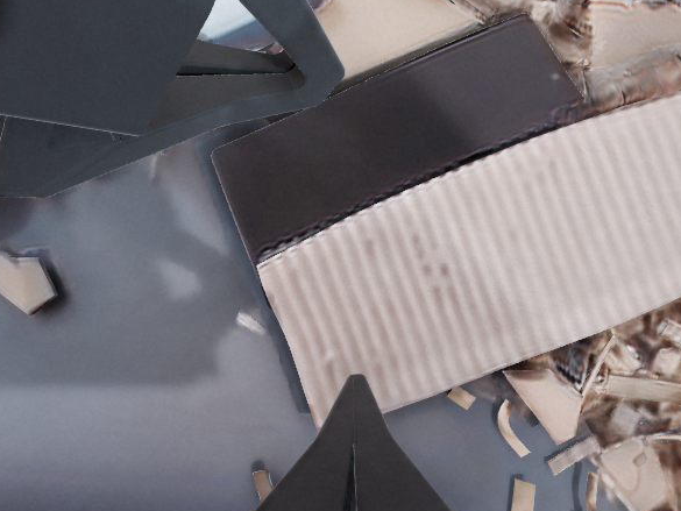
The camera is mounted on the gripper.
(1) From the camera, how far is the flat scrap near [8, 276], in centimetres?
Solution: 16.7
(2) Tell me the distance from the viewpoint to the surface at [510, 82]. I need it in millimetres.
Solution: 158
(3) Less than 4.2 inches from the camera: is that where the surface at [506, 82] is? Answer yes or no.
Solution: no
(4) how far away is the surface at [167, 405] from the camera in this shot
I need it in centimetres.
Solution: 15.3
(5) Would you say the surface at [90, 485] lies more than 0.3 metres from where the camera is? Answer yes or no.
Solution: no
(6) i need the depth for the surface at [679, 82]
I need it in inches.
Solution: 5.6
